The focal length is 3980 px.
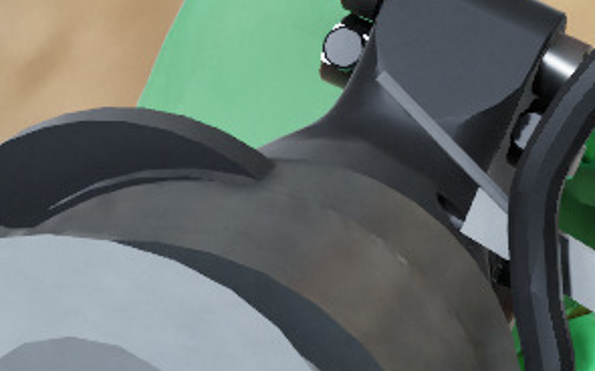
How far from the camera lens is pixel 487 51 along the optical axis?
57.1 centimetres

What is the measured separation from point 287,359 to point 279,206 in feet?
0.25

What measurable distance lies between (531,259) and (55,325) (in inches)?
2.65

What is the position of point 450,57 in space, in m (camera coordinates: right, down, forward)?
(0.022, -0.018, 0.571)

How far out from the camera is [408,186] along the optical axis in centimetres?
55.6

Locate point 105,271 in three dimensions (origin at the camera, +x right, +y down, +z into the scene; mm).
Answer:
(-20, 9, 408)

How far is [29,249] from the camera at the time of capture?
0.41 m

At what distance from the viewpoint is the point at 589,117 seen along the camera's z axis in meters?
0.44

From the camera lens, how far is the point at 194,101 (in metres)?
0.73

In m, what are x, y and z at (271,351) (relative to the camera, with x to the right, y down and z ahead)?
(-0.003, 0.017, 0.405)

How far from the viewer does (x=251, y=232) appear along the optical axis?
0.47 metres

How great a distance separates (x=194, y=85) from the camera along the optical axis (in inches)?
28.82

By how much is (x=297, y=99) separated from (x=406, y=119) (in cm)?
15.3

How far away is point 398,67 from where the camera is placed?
570 mm

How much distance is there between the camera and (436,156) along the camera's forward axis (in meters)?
0.57
